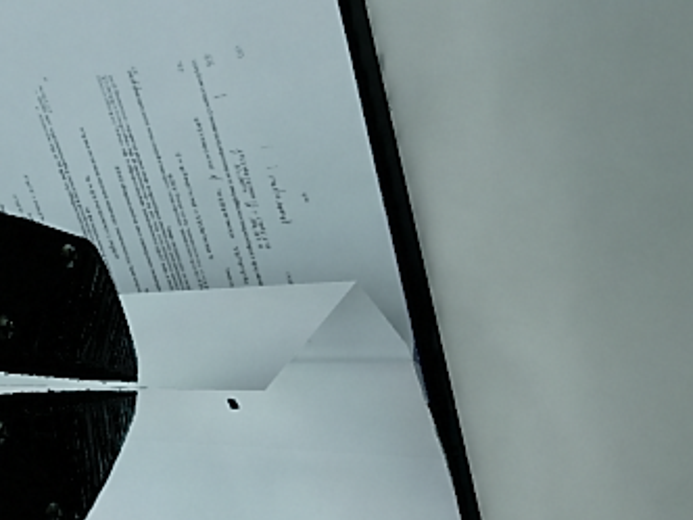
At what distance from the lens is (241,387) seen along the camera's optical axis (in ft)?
0.774

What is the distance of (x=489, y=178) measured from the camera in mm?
292

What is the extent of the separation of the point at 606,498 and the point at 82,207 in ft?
0.941

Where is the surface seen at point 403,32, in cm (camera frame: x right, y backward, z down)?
(2.2, -28.5, -8.3)

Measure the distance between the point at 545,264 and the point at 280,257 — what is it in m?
0.117

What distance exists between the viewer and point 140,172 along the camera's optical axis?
359 mm

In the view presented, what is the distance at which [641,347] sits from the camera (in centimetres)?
29.1

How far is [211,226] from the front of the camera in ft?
1.154

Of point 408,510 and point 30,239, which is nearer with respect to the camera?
point 30,239

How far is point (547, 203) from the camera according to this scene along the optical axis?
285mm

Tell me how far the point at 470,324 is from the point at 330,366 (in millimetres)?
68

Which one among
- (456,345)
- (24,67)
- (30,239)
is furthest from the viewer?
(24,67)

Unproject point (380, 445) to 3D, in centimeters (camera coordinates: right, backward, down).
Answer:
(1.7, -36.0, 9.1)

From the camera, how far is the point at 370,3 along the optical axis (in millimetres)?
287

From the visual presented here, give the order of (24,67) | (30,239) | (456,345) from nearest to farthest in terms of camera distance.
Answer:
(30,239), (456,345), (24,67)

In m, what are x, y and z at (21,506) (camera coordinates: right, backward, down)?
(-0.057, -0.133, 0.044)

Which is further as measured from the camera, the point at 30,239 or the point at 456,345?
the point at 456,345

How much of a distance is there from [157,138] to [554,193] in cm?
17.7

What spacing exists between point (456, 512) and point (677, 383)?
0.127 m

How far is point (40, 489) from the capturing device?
13.9 cm

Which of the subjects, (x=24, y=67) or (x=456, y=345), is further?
(x=24, y=67)

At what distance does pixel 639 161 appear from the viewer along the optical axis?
0.264m

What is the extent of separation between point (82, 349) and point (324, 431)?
229 mm
